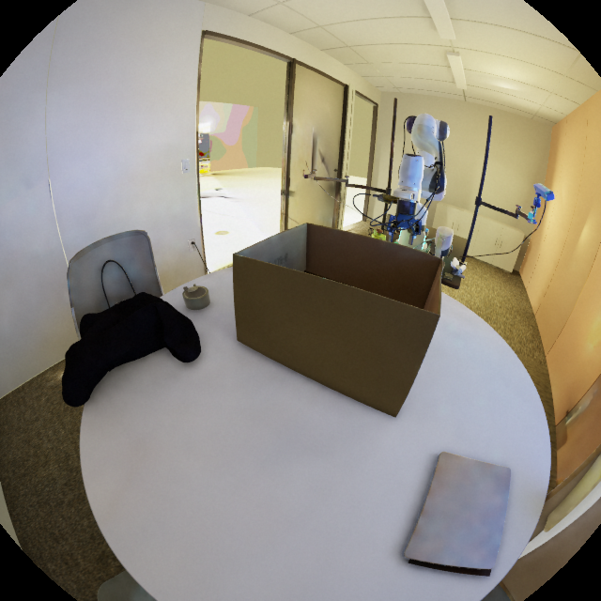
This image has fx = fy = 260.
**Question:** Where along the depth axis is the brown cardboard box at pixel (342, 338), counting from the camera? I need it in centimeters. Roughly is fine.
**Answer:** It's 52cm away.

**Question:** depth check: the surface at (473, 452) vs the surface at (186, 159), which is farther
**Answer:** The surface at (186, 159) is deeper.

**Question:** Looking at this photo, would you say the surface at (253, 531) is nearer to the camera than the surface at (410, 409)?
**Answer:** yes

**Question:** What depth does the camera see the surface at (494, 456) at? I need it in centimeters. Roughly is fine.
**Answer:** I'd say 40cm.

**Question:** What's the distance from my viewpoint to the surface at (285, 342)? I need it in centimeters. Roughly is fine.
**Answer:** 61cm from the camera.

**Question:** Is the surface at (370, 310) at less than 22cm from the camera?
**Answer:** no

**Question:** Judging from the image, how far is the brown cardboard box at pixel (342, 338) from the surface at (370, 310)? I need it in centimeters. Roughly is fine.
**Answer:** Best guess: 9cm.

